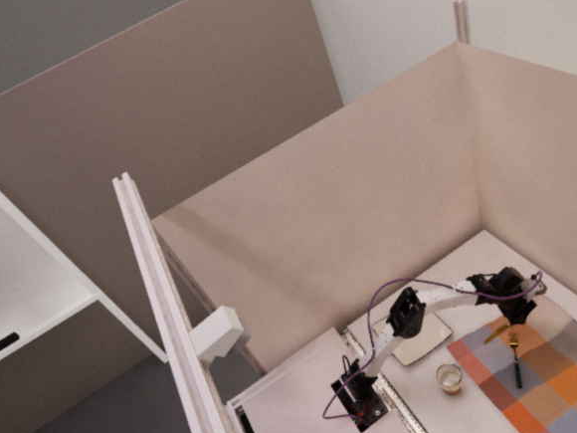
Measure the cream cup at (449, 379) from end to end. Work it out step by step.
Actual span ~ 9.7 cm
Opposite edges: (449, 363), (449, 394)
Span in the image = 394 - 363 = 31 px
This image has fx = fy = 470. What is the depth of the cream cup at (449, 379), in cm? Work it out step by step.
Distance = focal length * actual span / span in the image = 470 * 9.7 / 31 = 147.1 cm
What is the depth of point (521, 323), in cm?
153.7
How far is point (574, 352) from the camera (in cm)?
148.2
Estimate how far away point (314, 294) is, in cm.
168.6
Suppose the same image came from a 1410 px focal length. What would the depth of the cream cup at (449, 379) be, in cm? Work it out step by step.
Distance = focal length * actual span / span in the image = 1410 * 9.7 / 31 = 441.2 cm
